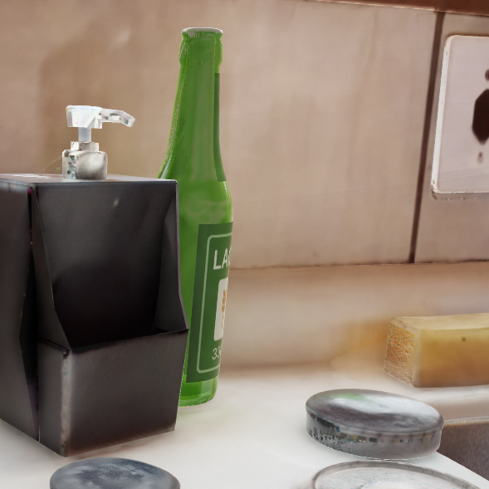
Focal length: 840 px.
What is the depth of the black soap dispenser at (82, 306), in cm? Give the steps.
True size: about 19.9 cm
Edges: (67, 106), (93, 450)
Apparent size = sqrt((93 - 67)^2 + (450 - 106)^2) = 345 px
Distance from the camera = focal length * true size / apparent size = 840 * 19.9 / 345 = 48.5 cm
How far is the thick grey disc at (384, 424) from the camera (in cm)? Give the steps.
True size: about 7.8 cm
Edges: (306, 415), (441, 432)
Apparent size = sqrt((441 - 306)^2 + (432 - 415)^2) = 136 px
Distance from the camera = focal length * true size / apparent size = 840 * 7.8 / 136 = 48.2 cm
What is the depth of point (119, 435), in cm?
49.5
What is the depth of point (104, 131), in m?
0.607
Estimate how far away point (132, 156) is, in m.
0.617
